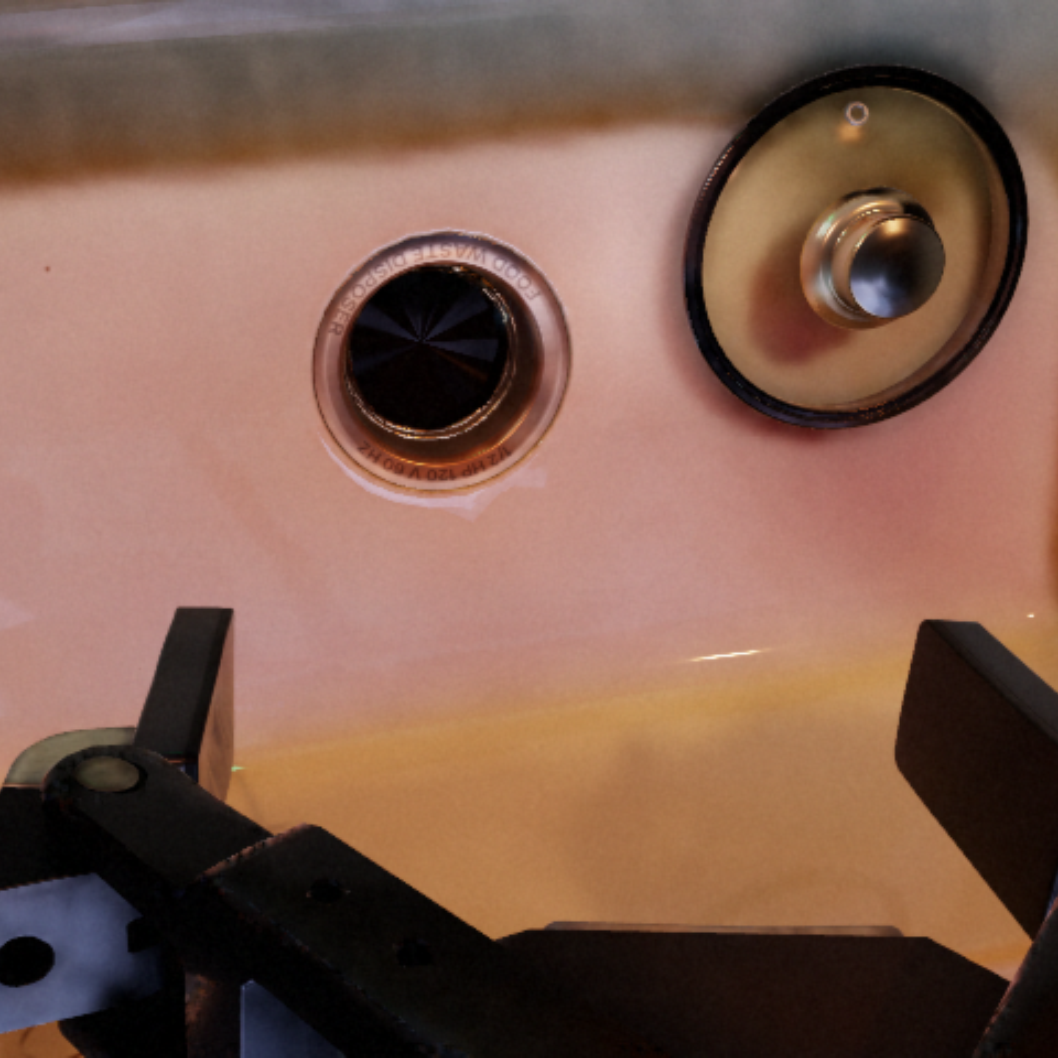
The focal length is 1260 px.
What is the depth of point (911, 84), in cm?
52.0
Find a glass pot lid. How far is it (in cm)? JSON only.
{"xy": [873, 265], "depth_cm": 50.6}
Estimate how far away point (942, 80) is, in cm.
51.9
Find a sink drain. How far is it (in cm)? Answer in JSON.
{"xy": [486, 358], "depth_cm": 60.5}
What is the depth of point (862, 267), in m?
0.51
